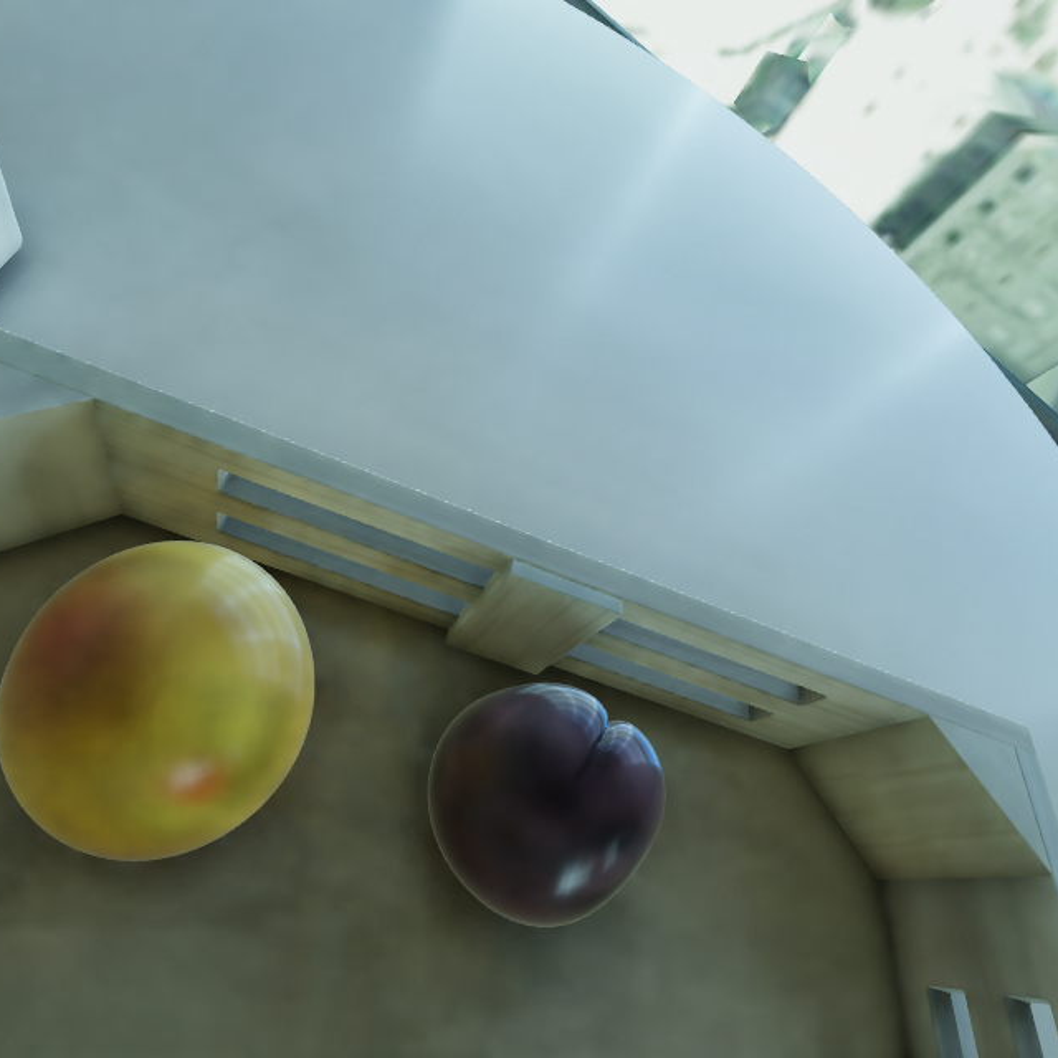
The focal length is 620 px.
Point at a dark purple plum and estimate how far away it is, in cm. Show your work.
Position in the image: (548, 761)
Endpoints: (472, 895), (604, 710)
Size in pixels = sqrt((604 - 472)^2 + (895 - 710)^2) = 227 px
Actual size: about 4.8 cm
Depth = focal length * actual size / size in pixels = 620 * 4.8 / 227 = 13.1 cm
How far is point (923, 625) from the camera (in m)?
0.271
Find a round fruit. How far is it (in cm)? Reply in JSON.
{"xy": [157, 726], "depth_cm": 9.8}
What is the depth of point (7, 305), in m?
0.201
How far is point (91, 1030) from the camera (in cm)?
12.1
